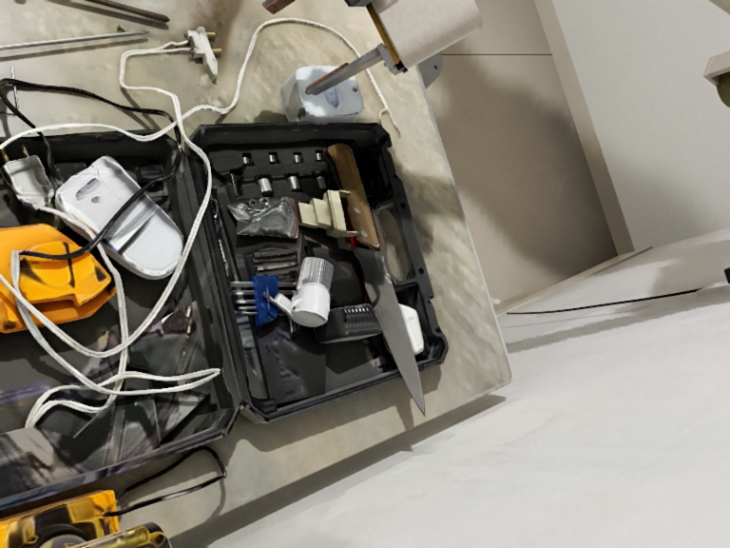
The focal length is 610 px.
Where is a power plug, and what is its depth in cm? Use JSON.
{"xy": [36, 188], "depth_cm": 53.9}
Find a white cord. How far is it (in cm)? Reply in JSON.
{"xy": [36, 413], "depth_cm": 52.8}
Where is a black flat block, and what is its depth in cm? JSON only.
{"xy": [349, 326], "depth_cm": 65.6}
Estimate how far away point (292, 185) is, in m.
0.707
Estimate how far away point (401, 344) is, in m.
0.700
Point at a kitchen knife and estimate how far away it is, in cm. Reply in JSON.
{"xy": [381, 298], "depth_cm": 70.7}
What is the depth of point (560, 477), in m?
0.508
